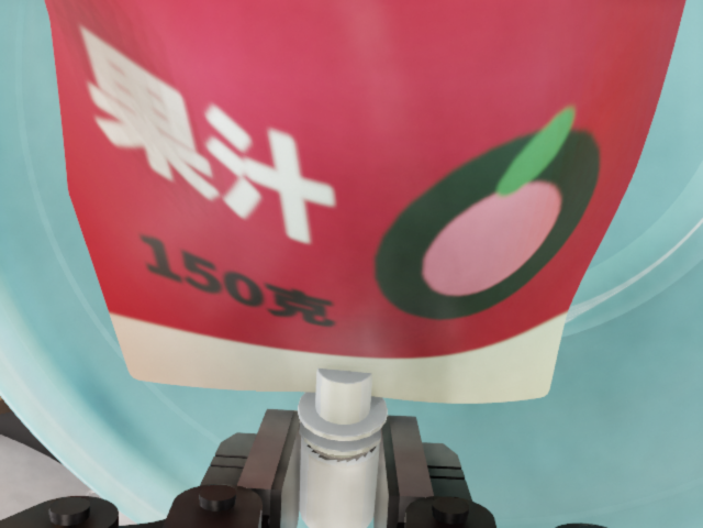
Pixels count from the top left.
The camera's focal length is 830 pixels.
Q1. When you look at this picture and think about how far things are from the camera, which would you say is nearer, point (221, 509) or point (494, 363)?
A1. Point (221, 509)

Q2. When you look at this picture and think about how far things are from the camera, which would you say is nearer, point (432, 196) or point (100, 352)?
A2. Point (432, 196)

Q3. When you look at this picture and think about how far things are from the camera, which would you say is nearer, point (95, 448) or point (176, 319)?
A3. Point (176, 319)

Q4. Given 98 mm, is point (290, 278) nearer the camera than that? (yes/no)
A4. No

